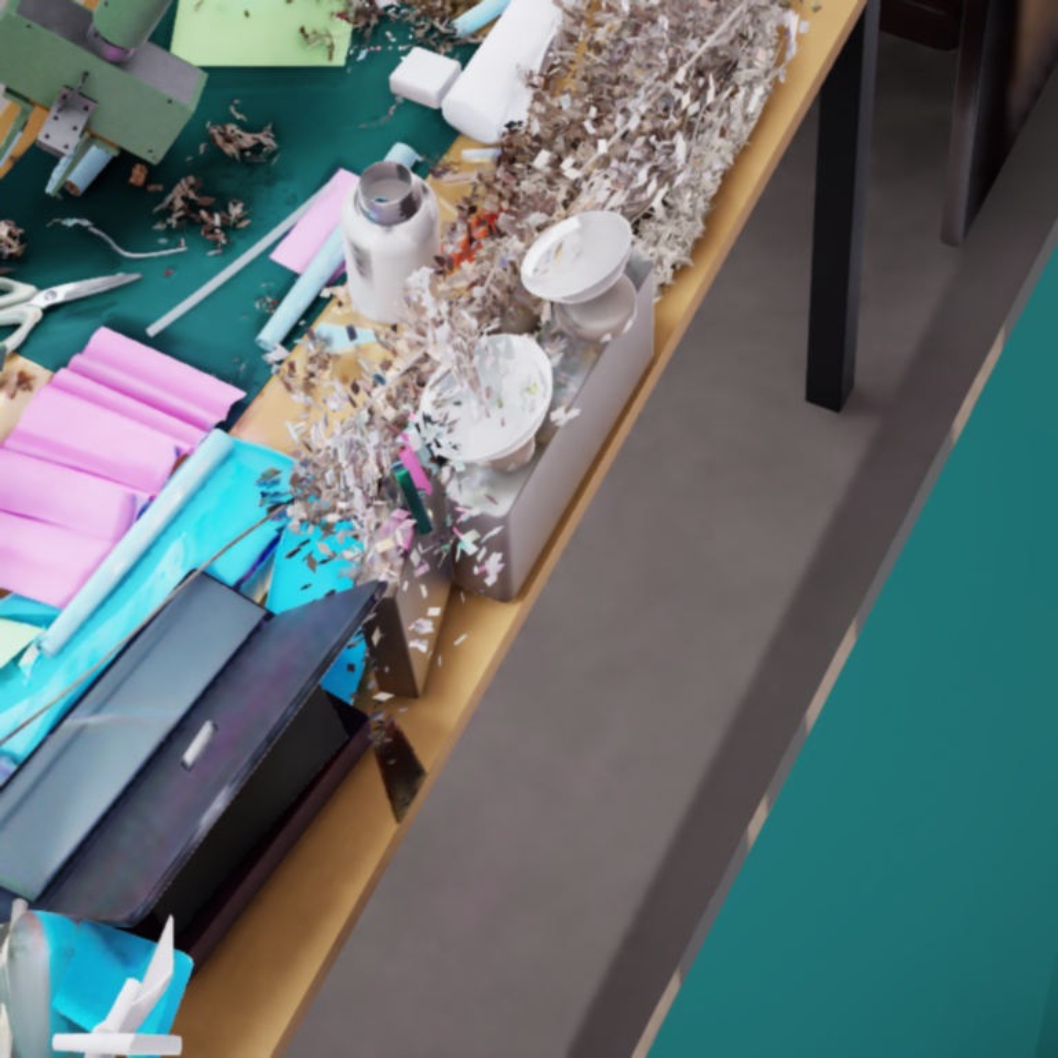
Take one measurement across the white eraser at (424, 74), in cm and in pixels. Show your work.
Physical span: about 4.3 cm
Edge pixels: (415, 101), (433, 52)
Span in pixels = sqrt((433 - 415)^2 + (101 - 52)^2) = 52 px
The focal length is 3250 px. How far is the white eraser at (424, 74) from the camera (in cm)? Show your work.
Depth = focal length * physical span / span in pixels = 3250 * 4.3 / 52 = 268.8 cm
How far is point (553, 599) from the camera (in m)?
3.246
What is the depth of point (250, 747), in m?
2.100
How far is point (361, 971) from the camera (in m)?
3.035
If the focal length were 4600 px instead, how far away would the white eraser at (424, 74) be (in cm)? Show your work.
Depth = focal length * physical span / span in pixels = 4600 * 4.3 / 52 = 380.4 cm
